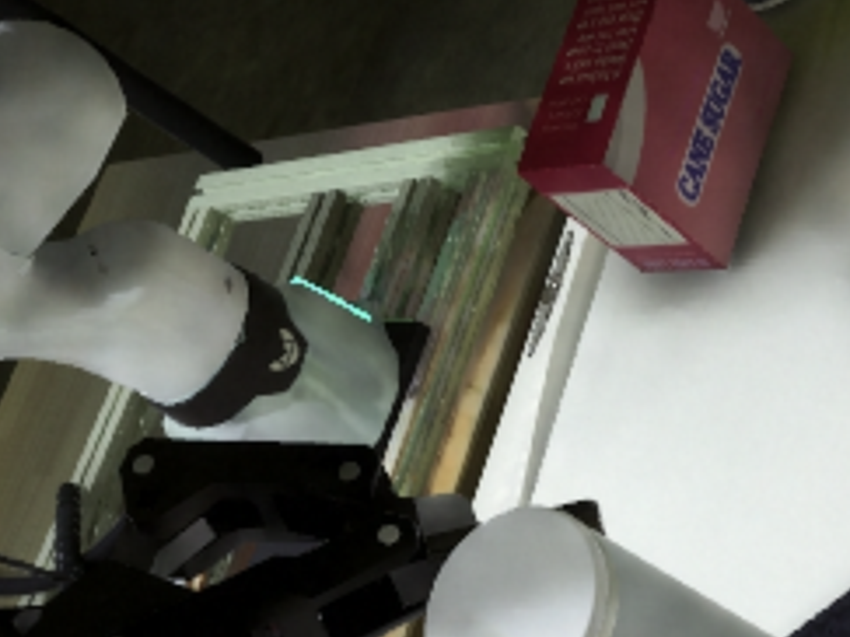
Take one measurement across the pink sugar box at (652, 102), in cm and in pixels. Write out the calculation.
Physical size ≈ 13.7 cm
Edge pixels: (553, 69), (765, 139)
Size in the image = √((765 - 553)² + (139 - 69)²) = 223 px
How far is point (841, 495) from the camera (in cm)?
82.5
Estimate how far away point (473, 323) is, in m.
1.25
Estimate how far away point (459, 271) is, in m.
1.25
